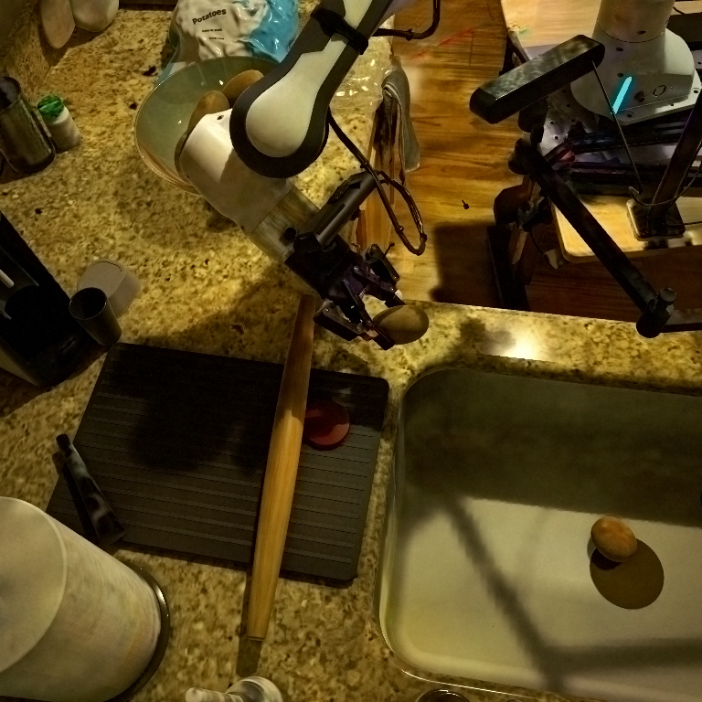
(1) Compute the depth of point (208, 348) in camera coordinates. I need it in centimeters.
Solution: 106.8 centimetres
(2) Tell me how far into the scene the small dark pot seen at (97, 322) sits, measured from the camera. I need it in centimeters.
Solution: 101.2 centimetres
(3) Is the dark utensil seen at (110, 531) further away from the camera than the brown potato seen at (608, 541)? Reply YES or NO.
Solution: NO
